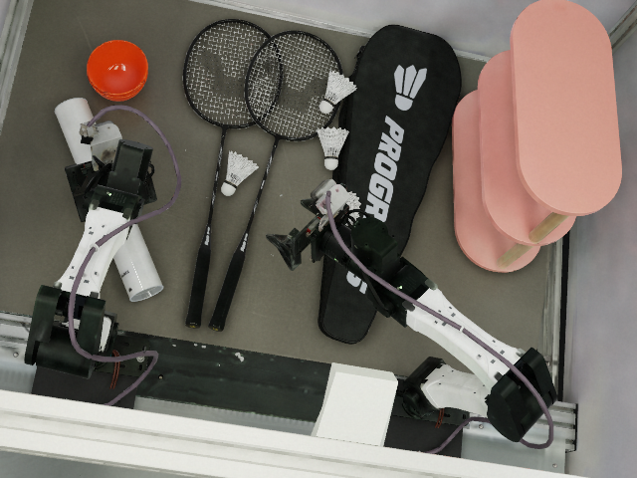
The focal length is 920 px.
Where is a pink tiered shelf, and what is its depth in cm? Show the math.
Location: (538, 183)
Opposite edges: (532, 3), (539, 250)
Size in pixels = sqrt((539 - 532)^2 + (250 - 3)^2) = 247 px
Actual size: about 44.4 cm
Depth = focal length * actual size / size in pixels = 920 * 44.4 / 247 = 165.4 cm
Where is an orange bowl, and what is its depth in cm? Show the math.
Location: (124, 72)
Opposite edges: (96, 46), (138, 88)
Size in pixels = sqrt((138 - 96)^2 + (88 - 46)^2) = 59 px
Actual size: about 12.0 cm
Depth = focal length * actual size / size in pixels = 920 * 12.0 / 59 = 187.1 cm
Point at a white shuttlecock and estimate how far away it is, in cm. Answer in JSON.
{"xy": [228, 186], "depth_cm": 178.5}
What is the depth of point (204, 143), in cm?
183.4
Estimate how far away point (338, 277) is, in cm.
177.9
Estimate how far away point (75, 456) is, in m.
0.66
